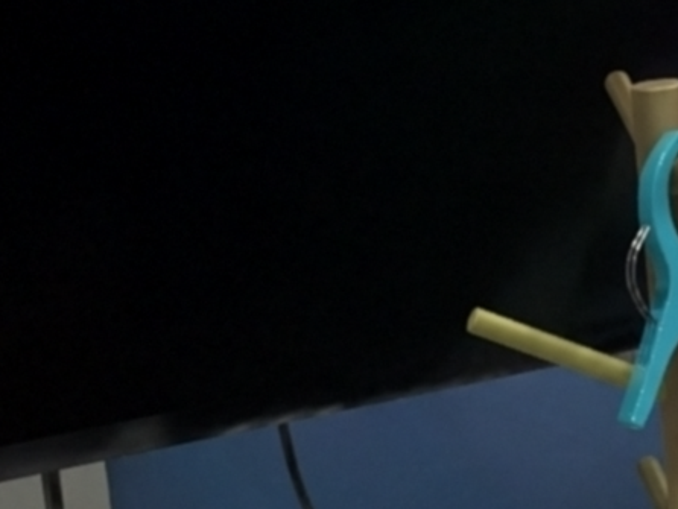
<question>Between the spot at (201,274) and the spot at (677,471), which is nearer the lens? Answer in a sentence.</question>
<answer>Of the spot at (677,471) and the spot at (201,274), nearest the camera position is the spot at (677,471).</answer>
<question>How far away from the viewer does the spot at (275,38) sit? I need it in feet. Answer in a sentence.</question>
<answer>The distance between the lens and the spot at (275,38) is 5.2 ft.</answer>
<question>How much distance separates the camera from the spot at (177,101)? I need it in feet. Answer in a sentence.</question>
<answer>Measured from the camera, the spot at (177,101) is 5.2 ft away.</answer>
